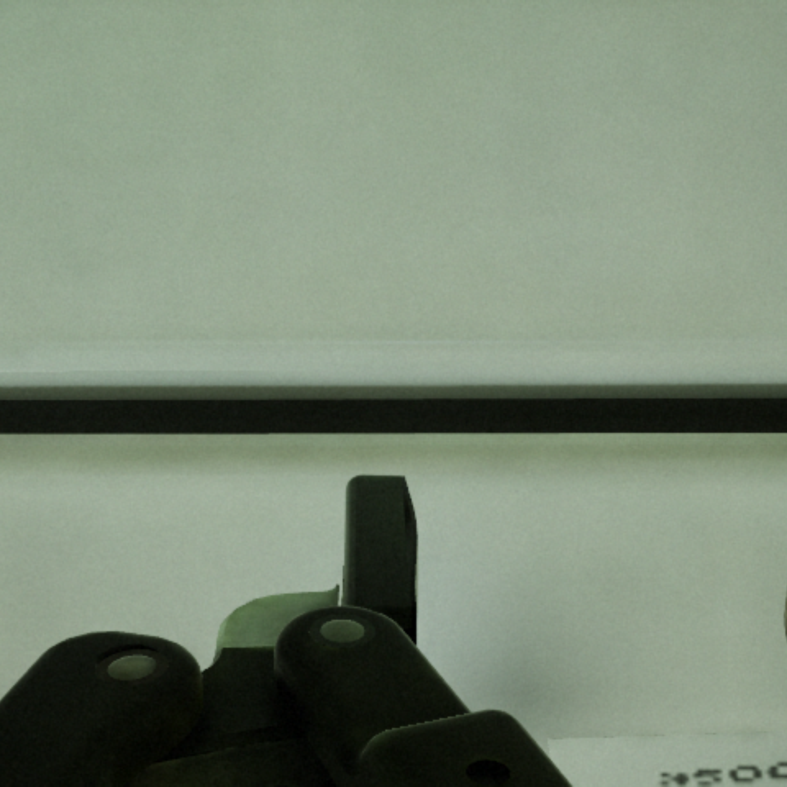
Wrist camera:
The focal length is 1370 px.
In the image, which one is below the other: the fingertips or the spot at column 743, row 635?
The spot at column 743, row 635 appears below the fingertips in the image.
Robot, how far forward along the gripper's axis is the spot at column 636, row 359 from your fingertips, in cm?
Approximately 11.1 centimeters.
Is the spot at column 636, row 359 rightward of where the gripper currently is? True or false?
True.
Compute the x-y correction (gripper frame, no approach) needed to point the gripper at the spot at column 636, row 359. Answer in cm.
Move the gripper 2.9 centimeters to the right and 1.2 centimeters down.
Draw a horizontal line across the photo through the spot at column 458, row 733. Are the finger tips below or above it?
In the photo, the finger tips are above the spot at column 458, row 733.
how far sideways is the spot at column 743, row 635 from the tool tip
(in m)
Maybe 0.048 meters to the right.
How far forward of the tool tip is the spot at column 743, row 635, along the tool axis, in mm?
86 millimeters more.
